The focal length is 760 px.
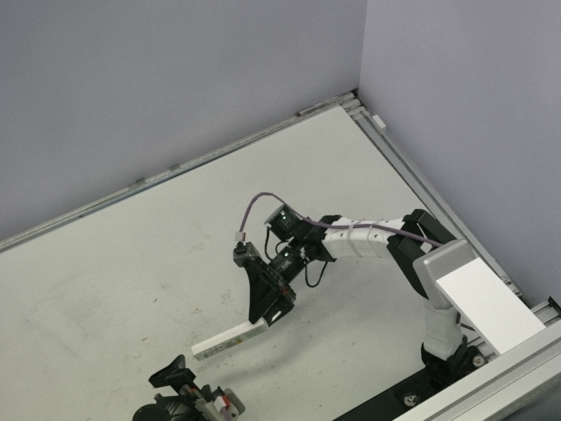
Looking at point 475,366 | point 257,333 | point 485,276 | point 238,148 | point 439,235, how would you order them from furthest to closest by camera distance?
point 238,148, point 475,366, point 257,333, point 439,235, point 485,276

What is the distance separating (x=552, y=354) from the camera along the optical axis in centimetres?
51.7

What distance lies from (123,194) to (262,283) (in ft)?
1.868

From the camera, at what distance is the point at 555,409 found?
4.936 feet

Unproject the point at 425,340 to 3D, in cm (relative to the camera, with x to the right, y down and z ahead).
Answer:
(26.7, 23.8, 140.5)

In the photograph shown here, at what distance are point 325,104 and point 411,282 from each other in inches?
33.54

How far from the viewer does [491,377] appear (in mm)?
499

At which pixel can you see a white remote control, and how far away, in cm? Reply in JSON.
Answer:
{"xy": [206, 351], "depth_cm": 143.5}

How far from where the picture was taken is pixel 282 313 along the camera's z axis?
147.3cm

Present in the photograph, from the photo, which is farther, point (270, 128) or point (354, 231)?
point (270, 128)

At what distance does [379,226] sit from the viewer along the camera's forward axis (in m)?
1.277

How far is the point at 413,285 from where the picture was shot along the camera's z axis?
125.7 cm

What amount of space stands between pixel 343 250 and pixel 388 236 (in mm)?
130

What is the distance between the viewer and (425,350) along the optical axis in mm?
1422

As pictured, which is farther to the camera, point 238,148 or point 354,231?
point 238,148

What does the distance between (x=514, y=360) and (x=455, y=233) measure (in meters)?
1.287

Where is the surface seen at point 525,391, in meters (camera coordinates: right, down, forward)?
(0.158, 0.117, 0.493)

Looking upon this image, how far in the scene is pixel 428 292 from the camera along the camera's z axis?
57.8 cm
